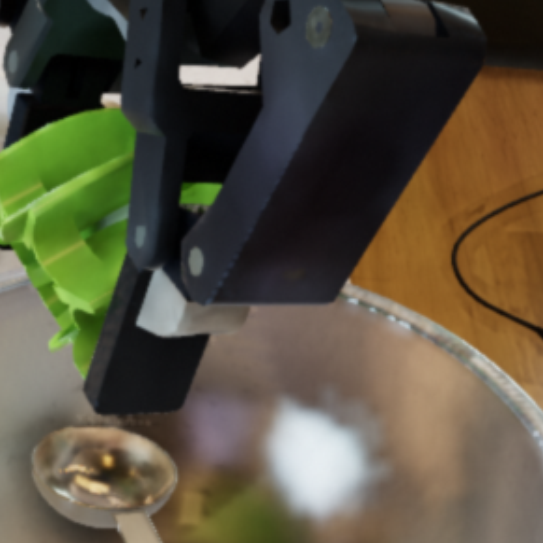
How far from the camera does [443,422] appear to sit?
1.206 feet

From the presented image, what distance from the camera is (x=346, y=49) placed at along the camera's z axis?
0.185m

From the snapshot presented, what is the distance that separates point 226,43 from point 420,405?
17.1 centimetres

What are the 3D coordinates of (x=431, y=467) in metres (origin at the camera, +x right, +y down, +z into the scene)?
(0.046, 0.056, 0.370)

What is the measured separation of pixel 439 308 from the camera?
2126mm

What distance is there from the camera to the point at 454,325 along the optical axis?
2.092 meters

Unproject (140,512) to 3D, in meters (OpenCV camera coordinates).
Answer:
(-0.036, 0.067, 0.352)

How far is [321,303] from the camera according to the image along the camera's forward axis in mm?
228

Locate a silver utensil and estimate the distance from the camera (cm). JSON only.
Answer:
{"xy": [88, 461], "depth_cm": 38.5}

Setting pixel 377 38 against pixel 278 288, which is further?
pixel 278 288

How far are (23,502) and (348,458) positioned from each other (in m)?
0.099

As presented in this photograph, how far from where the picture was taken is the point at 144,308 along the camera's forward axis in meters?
0.243

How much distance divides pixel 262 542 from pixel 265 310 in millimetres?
71

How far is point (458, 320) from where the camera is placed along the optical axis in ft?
6.909

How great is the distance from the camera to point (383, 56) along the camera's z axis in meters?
0.188

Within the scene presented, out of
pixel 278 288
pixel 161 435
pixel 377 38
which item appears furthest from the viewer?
pixel 161 435

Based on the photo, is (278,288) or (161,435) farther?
(161,435)
